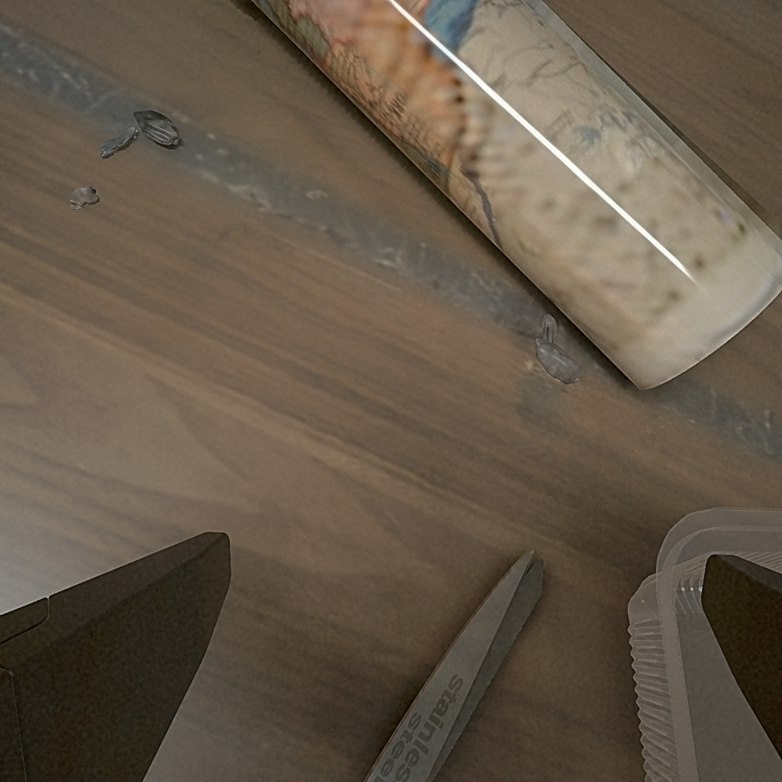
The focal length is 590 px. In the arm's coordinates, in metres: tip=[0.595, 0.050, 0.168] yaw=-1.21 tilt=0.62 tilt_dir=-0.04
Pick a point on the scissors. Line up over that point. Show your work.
Scissors: at (413, 761)
Spot straight below the gripper: (378, 578)
Error right in the picture ≈ 0.010 m
Error up in the picture ≈ -0.045 m
Picture right, in the arm's axes = (cos(yaw), sin(yaw)) = (cos(-1.21), sin(-1.21)) = (0.353, -0.936)
Picture up, in the arm's axes = (-sin(yaw), cos(yaw)) = (0.936, 0.353)
Move = error right × picture right + error up × picture up = 0.010 × (0.353, -0.936) + (-0.045) × (0.936, 0.353) = (-0.039, -0.025) m
New position = tip + move = (0.595, 0.050) + (-0.039, -0.025) = (0.556, 0.025) m
Distance to move = √((-0.039)² + (-0.025)²) = 0.046 m
Lined up to begin with (within 0.02 m)? 0.046 ≥ 0.02, so no
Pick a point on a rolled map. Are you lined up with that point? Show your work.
Rolled map: at (662, 259)
Spot straight below the gripper: (378, 578)
Error right in the picture ≈ 0.067 m
Error up in the picture ≈ 0.091 m
Picture right, in the arm's axes = (cos(yaw), sin(yaw)) = (cos(-1.21), sin(-1.21)) = (0.353, -0.936)
Picture up, in the arm's axes = (-sin(yaw), cos(yaw)) = (0.936, 0.353)
Move = error right × picture right + error up × picture up = 0.067 × (0.353, -0.936) + 0.091 × (0.936, 0.353) = (0.109, -0.031) m
New position = tip + move = (0.595, 0.050) + (0.109, -0.031) = (0.704, 0.019) m
Distance to move = √(0.109² + (-0.031)²) = 0.113 m
Lined up (within 0.02 m)? 0.113 ≥ 0.02, so no
